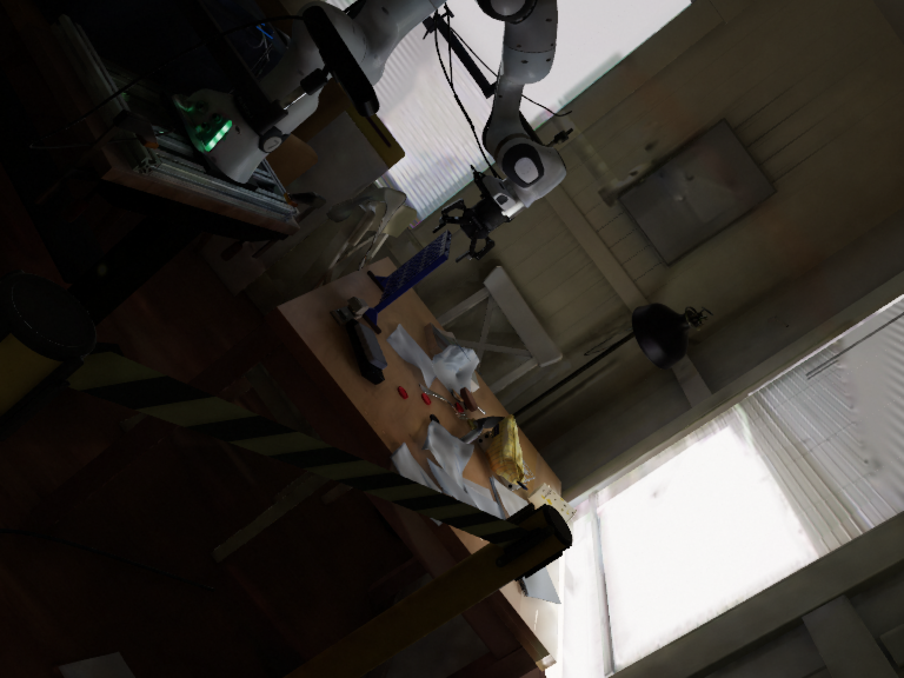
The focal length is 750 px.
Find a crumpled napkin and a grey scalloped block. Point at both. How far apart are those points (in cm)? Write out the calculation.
Crumpled napkin: at (446, 445), depth ≈ 166.5 cm
Grey scalloped block: at (361, 336), depth ≈ 157.6 cm
Difference across the image ≈ 29.9 cm
Depth difference = 166.5 - 157.6 = 8.9 cm
Distance = sqrt(difference across the image^2 + depth difference^2) = sqrt(29.9^2 + 8.9^2) = 31.2 cm
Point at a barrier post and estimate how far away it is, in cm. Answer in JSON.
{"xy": [53, 356], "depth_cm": 44.0}
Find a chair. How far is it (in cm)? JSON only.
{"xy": [512, 305], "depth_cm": 288.4}
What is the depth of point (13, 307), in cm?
43.1
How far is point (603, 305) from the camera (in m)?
2.89
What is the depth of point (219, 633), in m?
1.85
